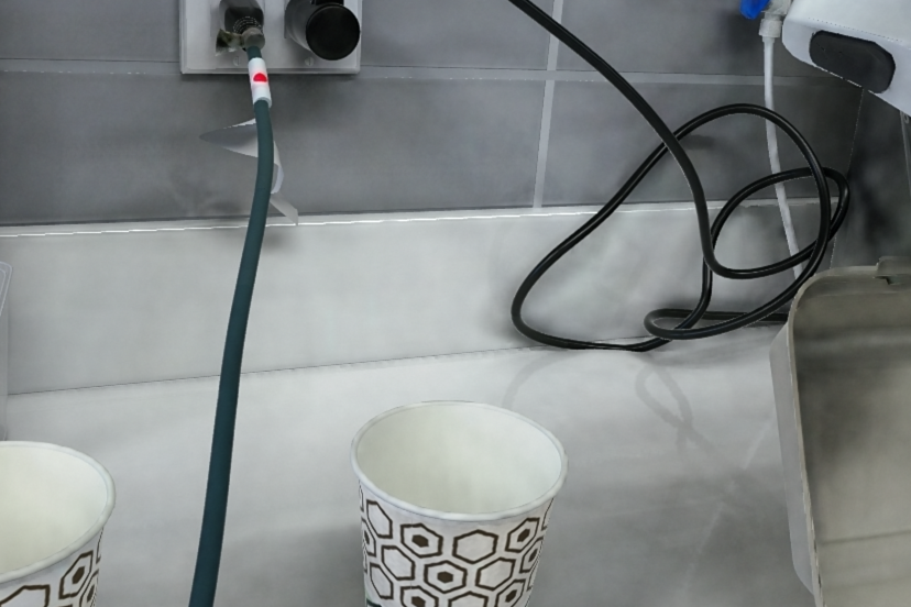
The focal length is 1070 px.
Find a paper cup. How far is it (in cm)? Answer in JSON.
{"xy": [446, 490], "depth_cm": 47.7}
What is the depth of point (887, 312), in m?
0.50
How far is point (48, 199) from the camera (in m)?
0.66
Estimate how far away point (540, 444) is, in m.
0.45
